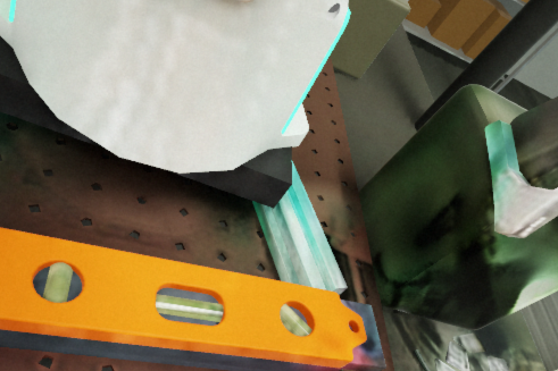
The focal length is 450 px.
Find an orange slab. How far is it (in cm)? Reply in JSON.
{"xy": [49, 303], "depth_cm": 17.6}
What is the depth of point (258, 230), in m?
0.290
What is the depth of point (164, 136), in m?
0.210
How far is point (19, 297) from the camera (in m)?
0.172
